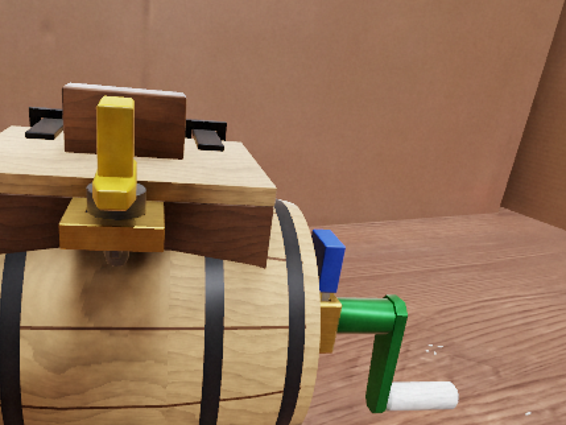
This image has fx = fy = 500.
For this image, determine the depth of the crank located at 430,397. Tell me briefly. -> 10.5 inches or so.
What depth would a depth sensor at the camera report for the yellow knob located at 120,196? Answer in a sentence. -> I'd estimate 5.1 inches.
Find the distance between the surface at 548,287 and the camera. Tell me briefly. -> 25.0 inches or so.
